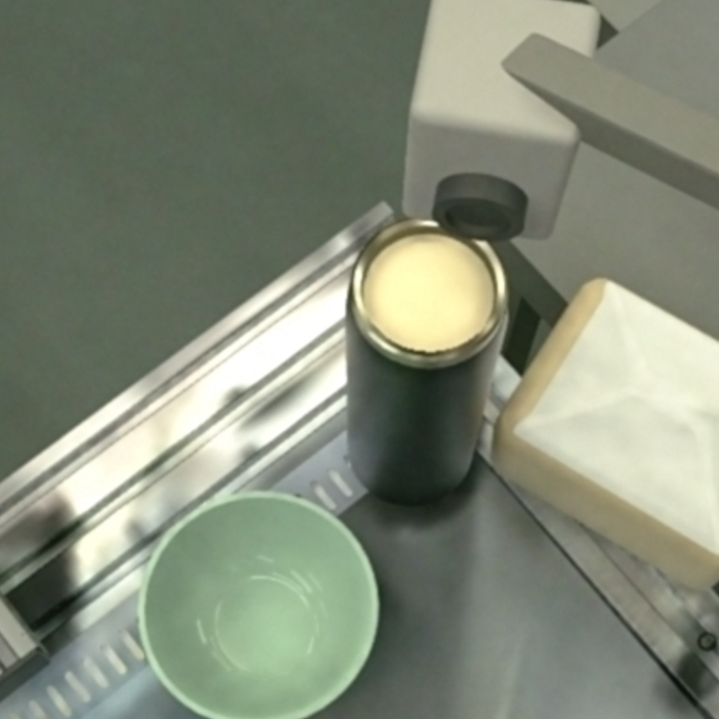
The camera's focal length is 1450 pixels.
foreground pick, the green bowl at (210,604) vs the dark flask at (411,320): The dark flask.
foreground pick, the spot at pixel (671,139) vs the spot at pixel (528,248): The spot at pixel (671,139).
foreground pick, the spot at pixel (409,676) vs the spot at pixel (352,361): The spot at pixel (352,361).
foreground pick, the spot at pixel (703,451) vs the spot at pixel (610,20): The spot at pixel (703,451).
the spot at pixel (352,361)–the green bowl at (210,604) distance: 18.0 cm.
lens-to-spot at pixel (631,510) distance: 65.5 cm.
